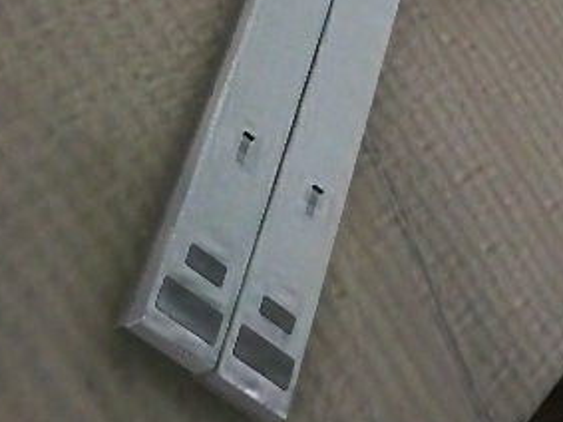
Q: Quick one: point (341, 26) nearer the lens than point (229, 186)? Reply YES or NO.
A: NO.
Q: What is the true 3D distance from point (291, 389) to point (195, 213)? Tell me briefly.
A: Approximately 60 mm.
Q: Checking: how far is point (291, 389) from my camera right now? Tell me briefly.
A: About 439 mm.
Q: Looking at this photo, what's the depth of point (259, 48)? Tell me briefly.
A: About 482 mm.
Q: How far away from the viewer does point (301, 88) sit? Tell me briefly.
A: Around 490 mm.
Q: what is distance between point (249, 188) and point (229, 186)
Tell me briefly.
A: 9 mm or so.
